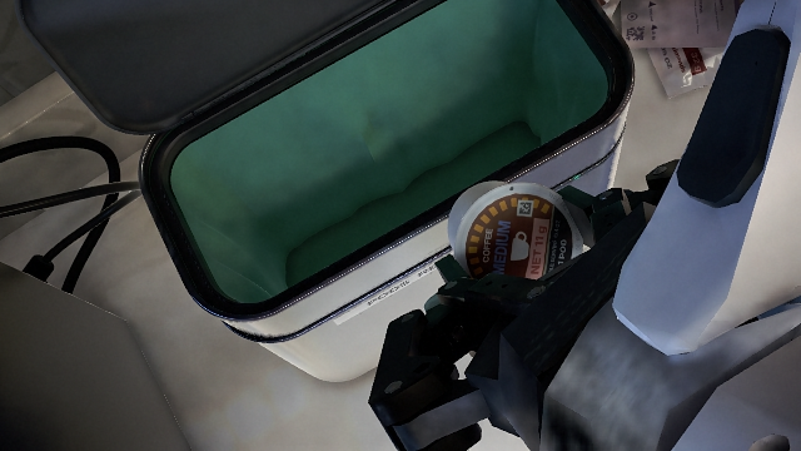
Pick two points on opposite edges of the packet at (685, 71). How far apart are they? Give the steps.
True size: about 3.4 cm
Edge pixels: (685, 47), (686, 92)
Size in the image = sqrt((686 - 685)^2 + (92 - 47)^2) = 45 px
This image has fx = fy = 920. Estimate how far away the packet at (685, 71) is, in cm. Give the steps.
Depth = focal length * true size / size in the image = 920 * 3.4 / 45 = 69.5 cm
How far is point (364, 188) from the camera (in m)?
0.615
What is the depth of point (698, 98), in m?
0.652
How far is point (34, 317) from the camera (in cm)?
50.6
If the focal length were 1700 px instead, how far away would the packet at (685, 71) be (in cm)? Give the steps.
Depth = focal length * true size / size in the image = 1700 * 3.4 / 45 = 128.4 cm
